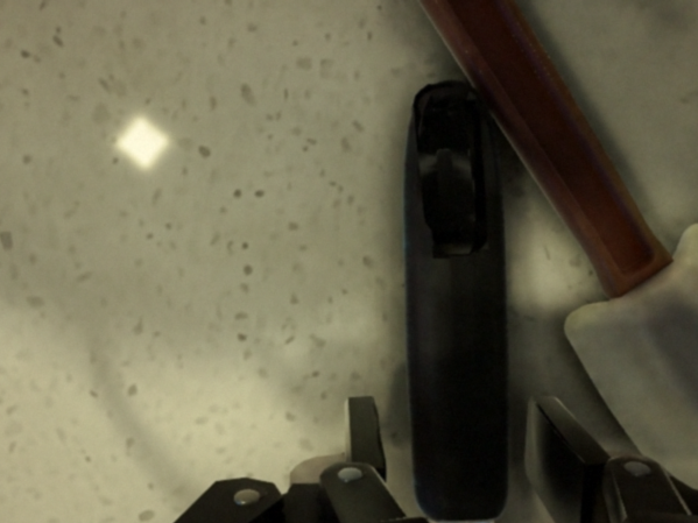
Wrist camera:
The gap from the gripper tips to point (7,333) is around 4.8 inches.
Centering the claw on point (76,57) means moving it 3.8 inches to the left and 3.7 inches up.
The approach-axis offset between the TCP and point (76,57) is 1.2 inches.
